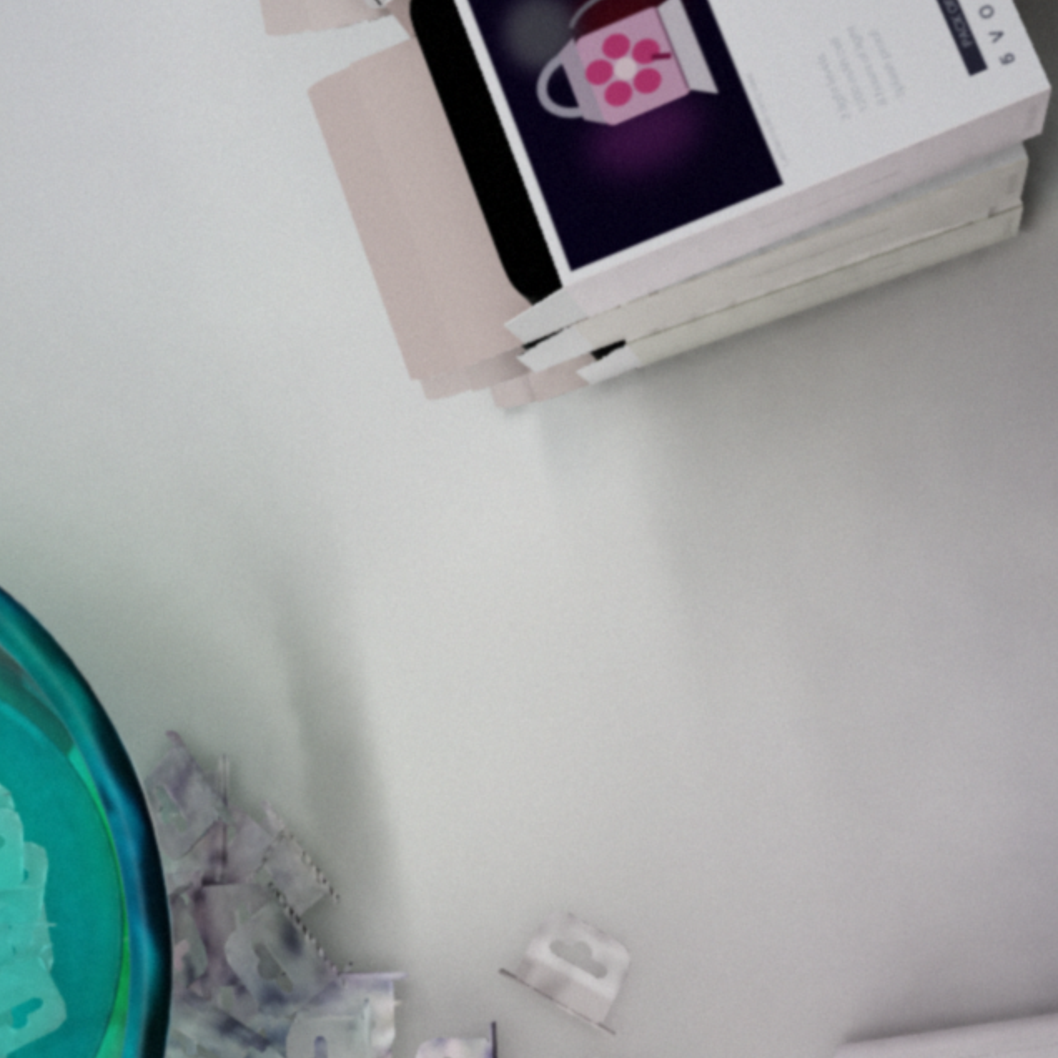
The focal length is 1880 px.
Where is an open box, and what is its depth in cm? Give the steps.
Location: (960, 200)
Edges: (440, 399), (1027, 166)
Size in the image = sqrt((1027 - 440)**2 + (399 - 166)**2) = 632 px
Physical size ~ 22.4 cm
Depth = focal length * physical size / size in the image = 1880 * 22.4 / 632 = 66.6 cm
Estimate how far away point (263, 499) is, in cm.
80.1
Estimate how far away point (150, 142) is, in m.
0.832
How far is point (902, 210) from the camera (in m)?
0.631
